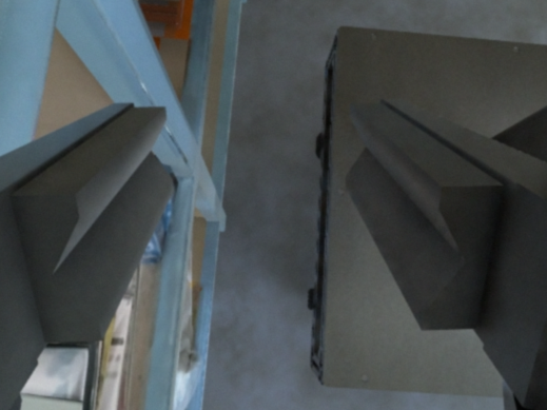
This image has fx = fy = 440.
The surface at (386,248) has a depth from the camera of 77 millimetres.
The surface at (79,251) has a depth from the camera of 62 millimetres.
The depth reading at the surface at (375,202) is 88 millimetres.
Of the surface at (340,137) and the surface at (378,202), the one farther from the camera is the surface at (340,137).
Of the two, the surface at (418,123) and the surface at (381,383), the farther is the surface at (381,383).
